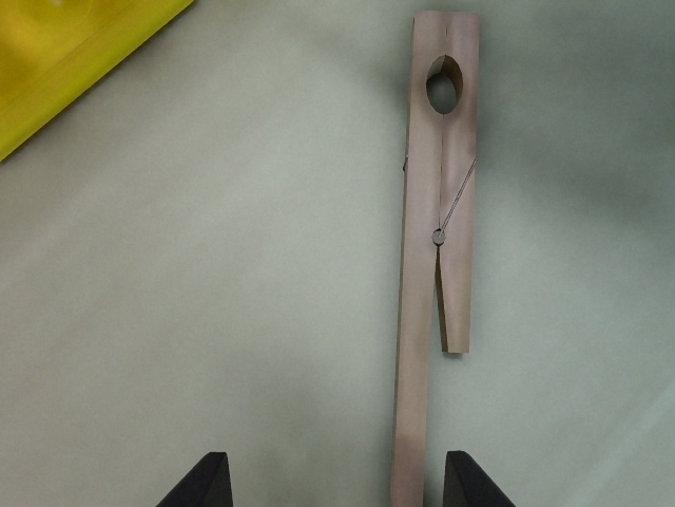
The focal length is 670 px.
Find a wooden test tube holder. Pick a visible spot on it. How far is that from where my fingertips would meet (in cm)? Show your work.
Where the fingertips would meet: at (337, 481), depth ~ 10.8 cm
Wooden test tube holder: at (432, 172), depth ~ 17.5 cm
Ahead = object depth - fingertip depth = 17.5 - 10.8 = 6.7 cm
Right of the fingertips ~ 2.5 cm
Down from the fingertips ~ -5.7 cm
Straight-line distance = sqrt(ahead**2 + right**2 + down**2) = sqrt(6.7**2 + 2.5**2 + (-5.7)**2) = 9.1 cm
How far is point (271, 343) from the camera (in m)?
0.183
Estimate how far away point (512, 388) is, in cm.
17.9
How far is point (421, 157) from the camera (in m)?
0.176
